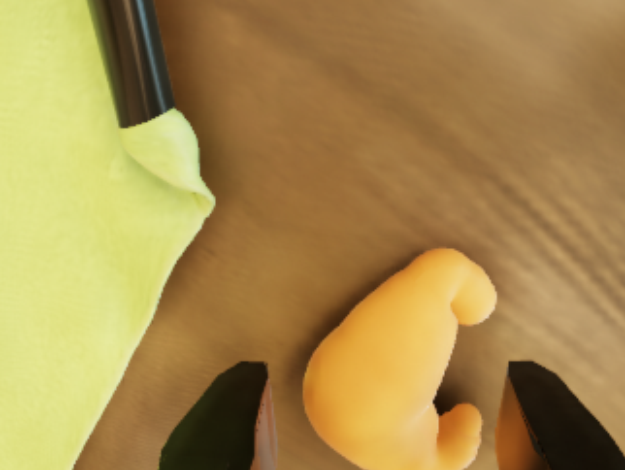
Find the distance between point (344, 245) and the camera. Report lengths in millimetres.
139 mm
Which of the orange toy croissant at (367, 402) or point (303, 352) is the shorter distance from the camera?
The orange toy croissant at (367, 402)
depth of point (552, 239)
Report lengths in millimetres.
133 mm
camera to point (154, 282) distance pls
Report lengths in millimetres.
140 mm
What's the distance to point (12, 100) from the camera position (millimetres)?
130 mm
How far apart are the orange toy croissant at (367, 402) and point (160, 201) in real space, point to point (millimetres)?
66 mm
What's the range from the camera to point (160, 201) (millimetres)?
133 mm
